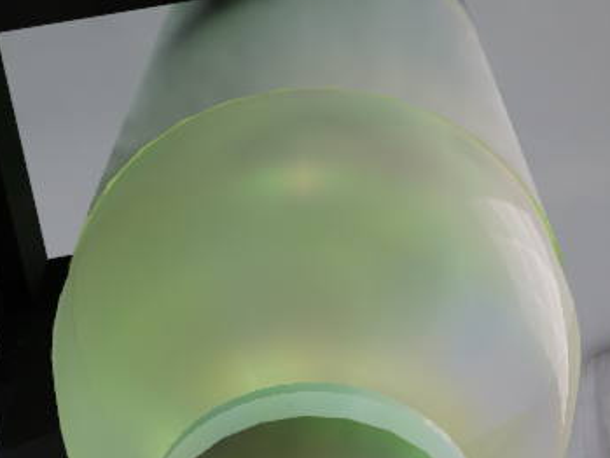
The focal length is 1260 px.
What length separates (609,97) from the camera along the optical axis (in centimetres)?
42.6

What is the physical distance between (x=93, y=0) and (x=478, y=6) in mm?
225

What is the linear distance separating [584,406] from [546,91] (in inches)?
7.73

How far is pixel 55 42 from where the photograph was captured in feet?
1.296

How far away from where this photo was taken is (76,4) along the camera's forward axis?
0.592ft

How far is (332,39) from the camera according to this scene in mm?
161

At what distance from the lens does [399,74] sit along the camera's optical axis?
154mm

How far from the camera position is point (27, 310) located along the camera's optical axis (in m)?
0.240

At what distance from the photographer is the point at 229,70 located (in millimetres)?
156

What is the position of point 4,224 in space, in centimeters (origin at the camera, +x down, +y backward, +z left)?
(-0.1, -23.6, 5.6)

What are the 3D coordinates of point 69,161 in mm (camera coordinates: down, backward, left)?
(-24, -446, 83)

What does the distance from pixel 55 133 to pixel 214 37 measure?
269 mm

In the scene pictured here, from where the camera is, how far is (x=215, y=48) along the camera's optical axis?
0.553 feet

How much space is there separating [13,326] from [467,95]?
4.37 inches

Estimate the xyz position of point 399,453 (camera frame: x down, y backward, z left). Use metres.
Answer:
(0.020, -0.112, -0.008)

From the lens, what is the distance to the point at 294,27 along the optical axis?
0.547ft
